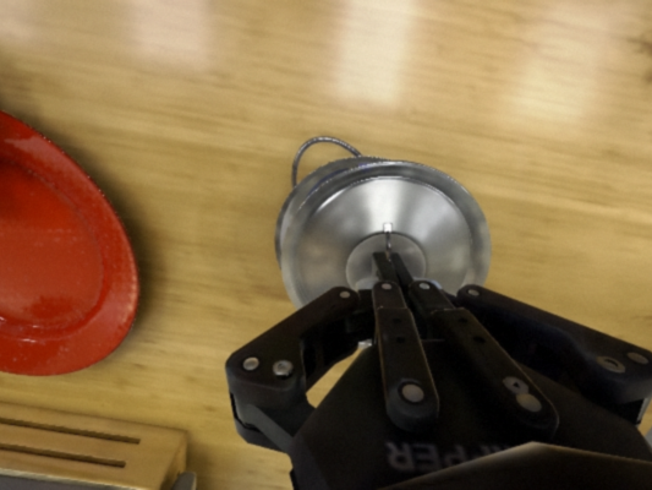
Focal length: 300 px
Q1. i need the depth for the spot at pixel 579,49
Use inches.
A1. 8.4 inches

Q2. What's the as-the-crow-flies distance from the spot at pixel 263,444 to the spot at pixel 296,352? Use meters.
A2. 0.029 meters

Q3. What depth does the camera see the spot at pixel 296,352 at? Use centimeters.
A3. 9.0 centimeters

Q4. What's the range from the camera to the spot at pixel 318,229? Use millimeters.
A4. 168 millimeters

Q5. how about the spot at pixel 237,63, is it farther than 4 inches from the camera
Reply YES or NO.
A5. YES

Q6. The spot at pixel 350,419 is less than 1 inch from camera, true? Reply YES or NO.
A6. NO

